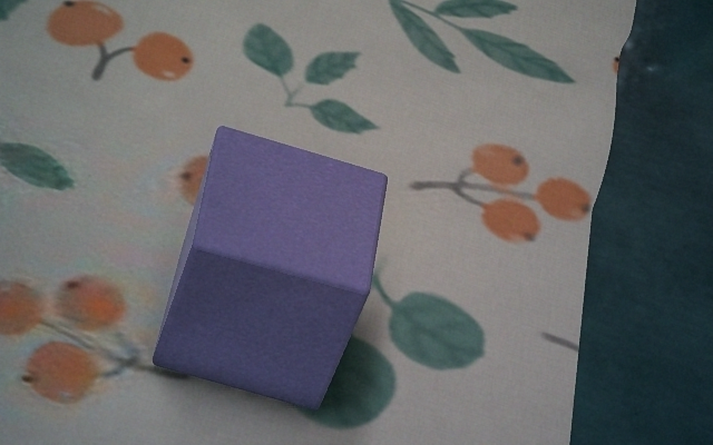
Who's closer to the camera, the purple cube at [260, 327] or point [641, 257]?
The purple cube at [260, 327], I think.
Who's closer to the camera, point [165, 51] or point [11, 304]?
Point [11, 304], I think.
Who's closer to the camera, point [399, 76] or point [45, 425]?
Point [45, 425], I think.
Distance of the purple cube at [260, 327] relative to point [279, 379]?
Roughly 0.021 m in a straight line.
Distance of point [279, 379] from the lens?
Depth: 0.530 m.
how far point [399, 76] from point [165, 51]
Somewhere around 0.086 m.
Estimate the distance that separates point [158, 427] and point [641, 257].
0.197 m or so.
